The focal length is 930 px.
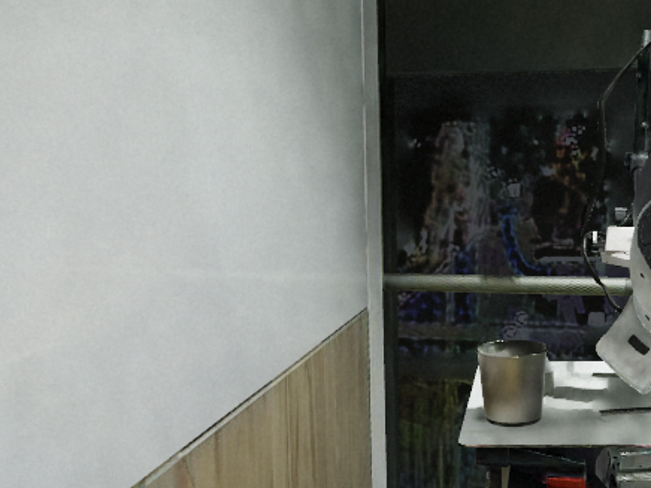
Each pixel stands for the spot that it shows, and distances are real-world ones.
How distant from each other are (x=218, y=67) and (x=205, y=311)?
0.936 feet

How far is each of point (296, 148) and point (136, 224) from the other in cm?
49.8

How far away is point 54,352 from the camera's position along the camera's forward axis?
77.9cm

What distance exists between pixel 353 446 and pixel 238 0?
0.89 metres

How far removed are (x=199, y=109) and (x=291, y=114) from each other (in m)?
0.32

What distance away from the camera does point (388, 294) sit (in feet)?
6.85

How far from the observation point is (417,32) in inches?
73.88

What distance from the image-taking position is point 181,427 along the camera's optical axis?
101.0 centimetres

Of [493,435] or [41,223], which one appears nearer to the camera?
[41,223]

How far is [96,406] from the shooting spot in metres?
0.84

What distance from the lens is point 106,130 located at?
85.6 cm

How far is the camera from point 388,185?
2.08 meters

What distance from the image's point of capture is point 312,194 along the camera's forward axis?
145.2 centimetres

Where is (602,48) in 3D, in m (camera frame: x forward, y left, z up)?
(1.777, -0.540, 0.381)

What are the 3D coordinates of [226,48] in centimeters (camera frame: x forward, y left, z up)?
(111.8, 11.8, 23.4)
